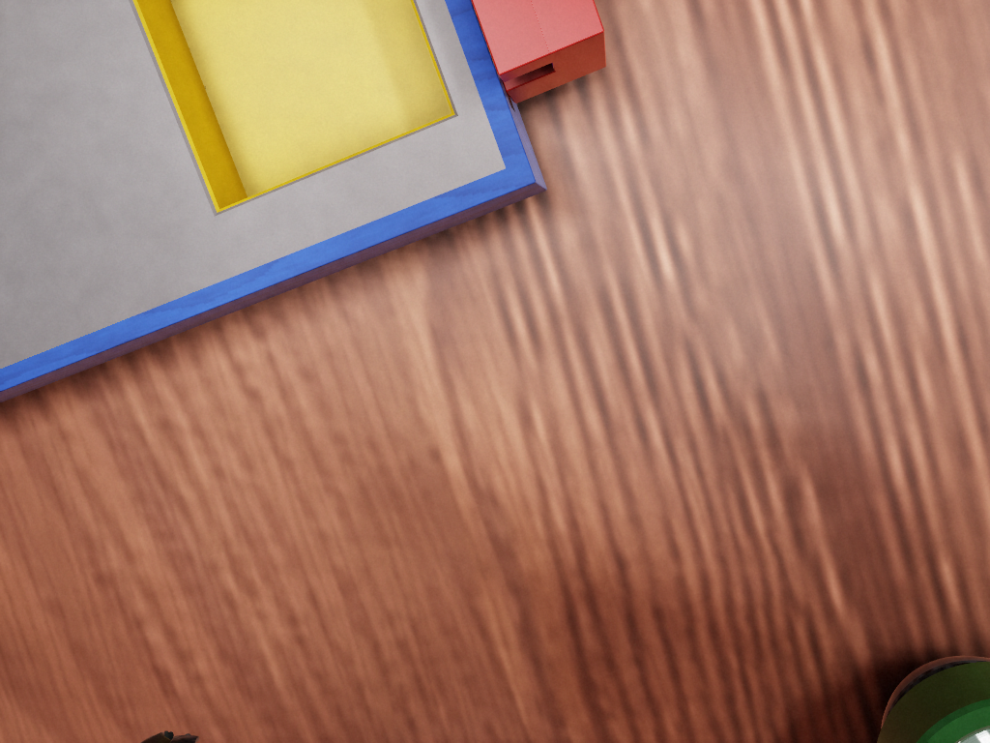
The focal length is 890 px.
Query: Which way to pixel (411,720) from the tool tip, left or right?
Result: Left.
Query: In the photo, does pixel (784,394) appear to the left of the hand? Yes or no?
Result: No.
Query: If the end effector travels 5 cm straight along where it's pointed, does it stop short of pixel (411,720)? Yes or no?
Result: Yes.
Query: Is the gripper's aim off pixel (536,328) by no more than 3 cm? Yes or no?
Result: Yes.
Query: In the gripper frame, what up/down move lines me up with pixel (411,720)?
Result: Down: 7.2 cm.
